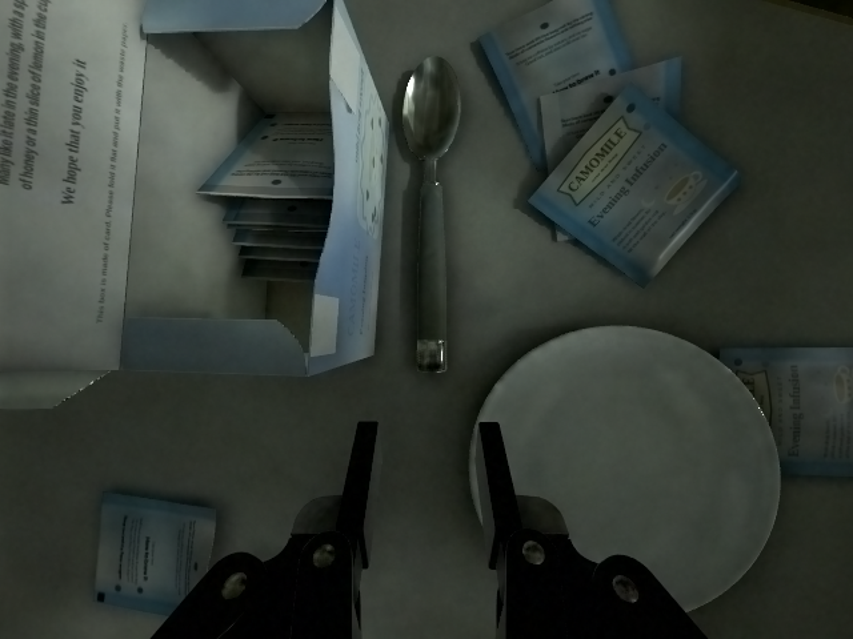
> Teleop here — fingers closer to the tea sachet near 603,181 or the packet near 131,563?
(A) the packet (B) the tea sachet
(B)
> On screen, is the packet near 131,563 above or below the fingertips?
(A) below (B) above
(A)
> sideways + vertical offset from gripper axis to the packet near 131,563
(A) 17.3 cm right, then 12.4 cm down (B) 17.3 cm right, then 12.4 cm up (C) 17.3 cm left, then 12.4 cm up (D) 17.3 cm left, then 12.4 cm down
(D)
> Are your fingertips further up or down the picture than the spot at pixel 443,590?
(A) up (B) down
(A)
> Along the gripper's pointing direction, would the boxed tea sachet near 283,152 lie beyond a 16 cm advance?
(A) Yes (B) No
(B)
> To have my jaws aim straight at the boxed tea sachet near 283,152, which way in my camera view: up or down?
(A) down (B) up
(B)
